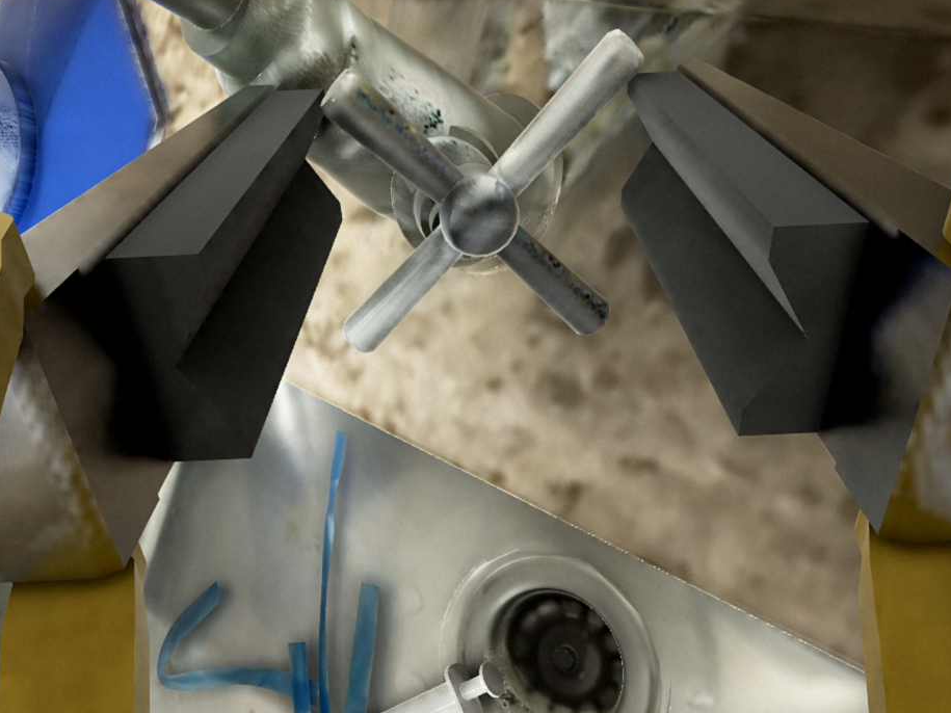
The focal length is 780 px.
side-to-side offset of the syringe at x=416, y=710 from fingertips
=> left: 2.8 centimeters
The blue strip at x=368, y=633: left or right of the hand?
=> left
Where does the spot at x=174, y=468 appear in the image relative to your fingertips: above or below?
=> below
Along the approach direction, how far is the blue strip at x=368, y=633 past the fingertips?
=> 14.3 centimeters
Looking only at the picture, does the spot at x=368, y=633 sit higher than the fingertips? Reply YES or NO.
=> NO
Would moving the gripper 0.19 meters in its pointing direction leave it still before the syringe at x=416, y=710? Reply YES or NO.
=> NO
